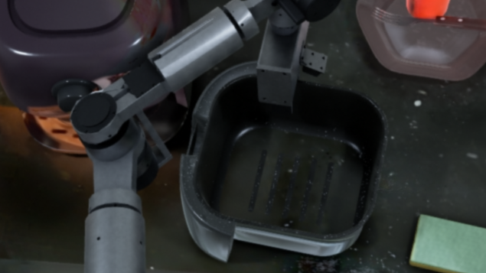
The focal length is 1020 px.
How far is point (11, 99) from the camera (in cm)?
139.1
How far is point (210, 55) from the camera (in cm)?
113.3
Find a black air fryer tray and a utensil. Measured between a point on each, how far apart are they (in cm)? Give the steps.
Black air fryer tray: pixel (233, 114), depth ≈ 148.2 cm
Utensil: pixel (471, 26), depth ≈ 151.8 cm
Offset in the image plane ≈ 38.0 cm
Depth offset = 151.8 - 148.2 = 3.6 cm
Straight-line distance = √(offset in the image plane² + depth offset²) = √(38.0² + 3.6²) = 38.2 cm
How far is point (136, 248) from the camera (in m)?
1.09
